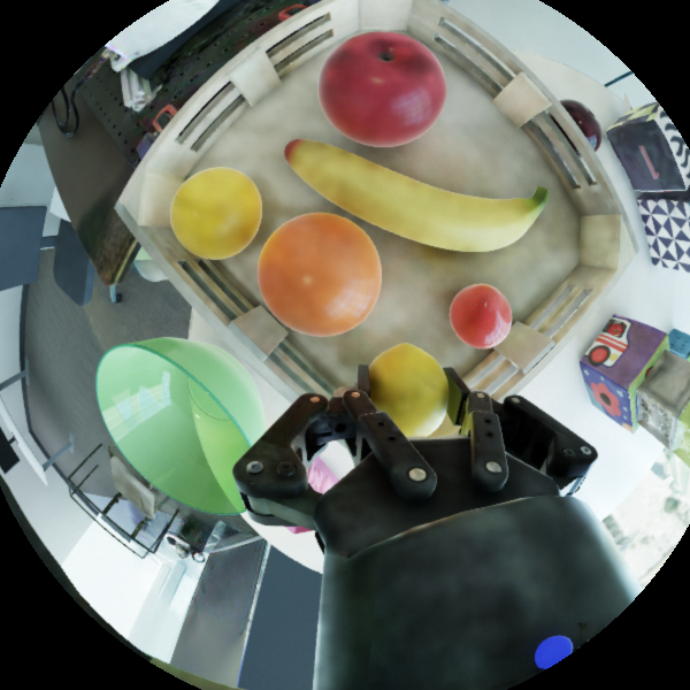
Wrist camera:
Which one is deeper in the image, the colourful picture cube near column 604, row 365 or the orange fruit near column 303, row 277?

Probably the colourful picture cube.

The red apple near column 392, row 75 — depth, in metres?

Depth: 0.075 m.

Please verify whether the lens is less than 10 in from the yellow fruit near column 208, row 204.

Yes.

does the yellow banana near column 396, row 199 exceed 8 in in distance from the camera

No.

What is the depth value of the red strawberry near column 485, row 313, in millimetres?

141 mm.

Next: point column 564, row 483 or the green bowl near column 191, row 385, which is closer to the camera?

The nearer one is point column 564, row 483.

